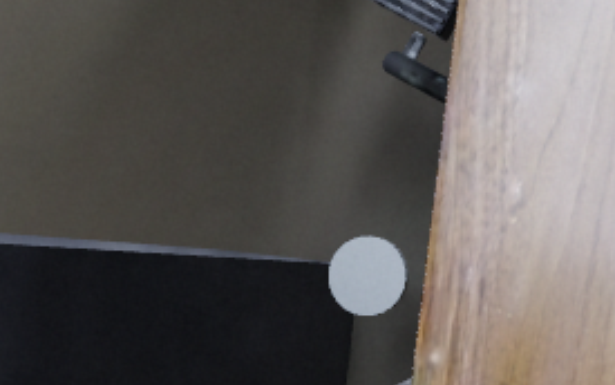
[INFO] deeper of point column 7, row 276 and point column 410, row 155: Point column 410, row 155.
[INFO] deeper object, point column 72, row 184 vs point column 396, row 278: Point column 72, row 184.
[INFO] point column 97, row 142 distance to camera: 1.67 metres.
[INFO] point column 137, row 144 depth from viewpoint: 1.66 metres.
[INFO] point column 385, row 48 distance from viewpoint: 1.60 metres.
